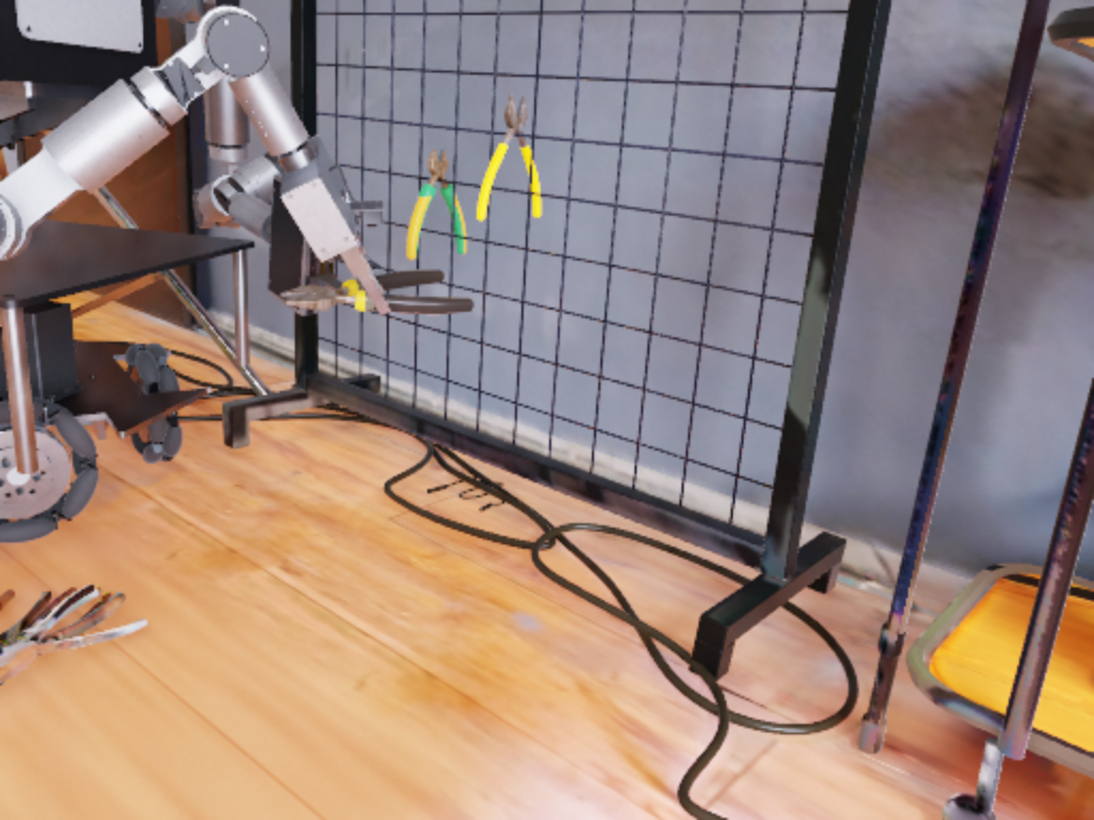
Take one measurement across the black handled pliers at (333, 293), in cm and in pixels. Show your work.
Physical size ≈ 9.1 cm
Opposite edges: (286, 291), (369, 295)
Size in pixels = √((369 - 286)² + (295 - 291)²) = 83 px
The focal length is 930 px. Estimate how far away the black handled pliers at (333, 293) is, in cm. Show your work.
Depth = focal length · physical size / size in pixels = 930 · 9.1 / 83 = 102.0 cm
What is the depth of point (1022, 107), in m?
0.677
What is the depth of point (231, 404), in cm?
145.0
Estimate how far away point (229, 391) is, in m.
1.689
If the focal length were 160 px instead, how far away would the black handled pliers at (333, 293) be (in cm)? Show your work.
Depth = focal length · physical size / size in pixels = 160 · 9.1 / 83 = 17.5 cm
